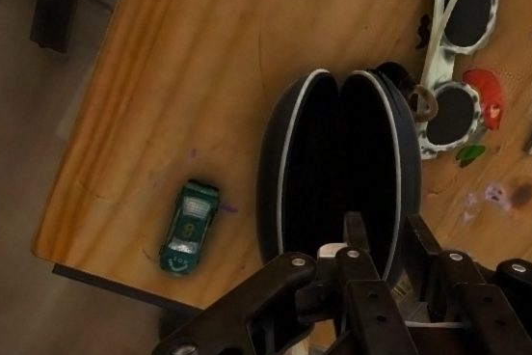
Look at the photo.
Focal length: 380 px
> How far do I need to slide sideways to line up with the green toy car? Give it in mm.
Estimate: 116 millimetres to the left.
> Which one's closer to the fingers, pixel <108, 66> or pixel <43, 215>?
Looks like pixel <108, 66>.
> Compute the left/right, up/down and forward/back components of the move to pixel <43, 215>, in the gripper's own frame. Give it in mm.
Move the gripper 207 millimetres to the left, 24 millimetres down and 75 millimetres forward.
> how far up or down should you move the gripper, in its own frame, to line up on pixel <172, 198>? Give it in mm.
The gripper should go 18 millimetres down.
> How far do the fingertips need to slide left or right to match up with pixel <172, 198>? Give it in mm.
Just about 128 millimetres to the left.
